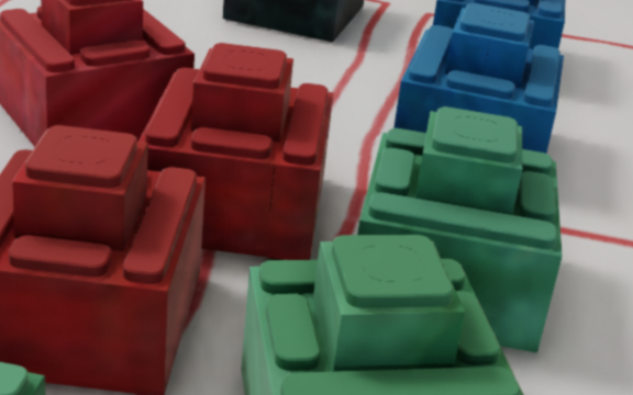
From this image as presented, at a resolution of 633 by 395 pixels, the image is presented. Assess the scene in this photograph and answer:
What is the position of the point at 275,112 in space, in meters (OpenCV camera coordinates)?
(-0.007, -0.015, 0.179)

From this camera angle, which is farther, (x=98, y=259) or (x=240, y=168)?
(x=240, y=168)

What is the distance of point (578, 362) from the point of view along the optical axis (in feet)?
0.56

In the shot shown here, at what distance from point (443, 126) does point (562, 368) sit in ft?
0.14

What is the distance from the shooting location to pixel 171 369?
0.519 feet

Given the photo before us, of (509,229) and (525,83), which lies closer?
(509,229)

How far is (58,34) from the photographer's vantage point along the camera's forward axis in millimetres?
208

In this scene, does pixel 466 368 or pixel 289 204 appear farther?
pixel 289 204

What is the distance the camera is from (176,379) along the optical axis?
156 millimetres

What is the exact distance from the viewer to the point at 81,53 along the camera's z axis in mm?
202

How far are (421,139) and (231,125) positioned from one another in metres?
0.03

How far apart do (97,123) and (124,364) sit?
7.2 centimetres

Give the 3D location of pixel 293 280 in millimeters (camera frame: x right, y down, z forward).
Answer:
(-3, 12, 144)

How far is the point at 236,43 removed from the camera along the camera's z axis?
0.883 feet

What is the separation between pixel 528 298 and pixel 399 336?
0.04 meters

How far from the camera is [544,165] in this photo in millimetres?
181

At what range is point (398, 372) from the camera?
0.13 metres

